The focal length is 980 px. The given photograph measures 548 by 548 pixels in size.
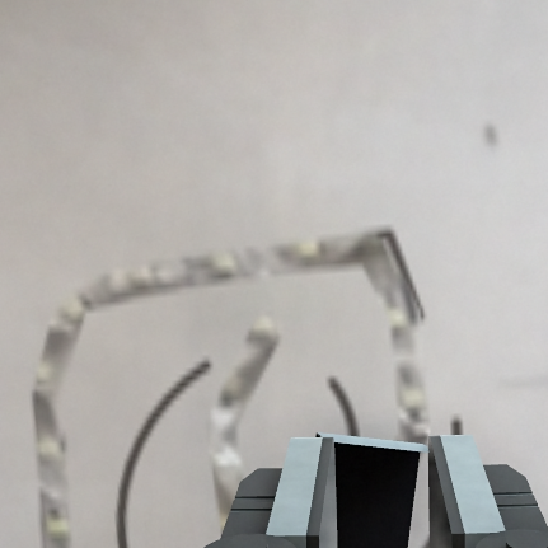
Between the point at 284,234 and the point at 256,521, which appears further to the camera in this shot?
the point at 284,234

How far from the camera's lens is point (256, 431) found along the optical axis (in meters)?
0.21

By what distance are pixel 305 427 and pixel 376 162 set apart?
0.06 metres

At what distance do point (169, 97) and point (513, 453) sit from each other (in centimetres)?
10.4

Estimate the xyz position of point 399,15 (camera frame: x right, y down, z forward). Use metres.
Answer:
(0.025, -0.052, 0.194)

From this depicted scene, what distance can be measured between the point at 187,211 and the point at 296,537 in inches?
3.81

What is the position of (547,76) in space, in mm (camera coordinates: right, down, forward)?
(55, -40, 194)

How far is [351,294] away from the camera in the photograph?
205mm

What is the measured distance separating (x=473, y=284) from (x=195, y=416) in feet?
0.21

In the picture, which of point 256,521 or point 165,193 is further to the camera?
point 165,193

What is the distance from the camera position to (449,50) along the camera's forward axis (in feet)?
0.64

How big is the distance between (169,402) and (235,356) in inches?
0.68

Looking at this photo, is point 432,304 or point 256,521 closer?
point 256,521

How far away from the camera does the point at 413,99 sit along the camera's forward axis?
19.7cm

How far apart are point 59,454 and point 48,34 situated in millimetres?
88

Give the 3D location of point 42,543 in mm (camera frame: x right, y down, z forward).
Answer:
(-50, 58, 220)

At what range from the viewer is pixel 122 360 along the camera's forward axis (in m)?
0.21

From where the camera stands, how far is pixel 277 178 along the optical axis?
0.20m

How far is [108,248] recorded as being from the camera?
0.681 feet

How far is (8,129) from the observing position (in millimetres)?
205

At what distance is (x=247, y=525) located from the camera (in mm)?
134
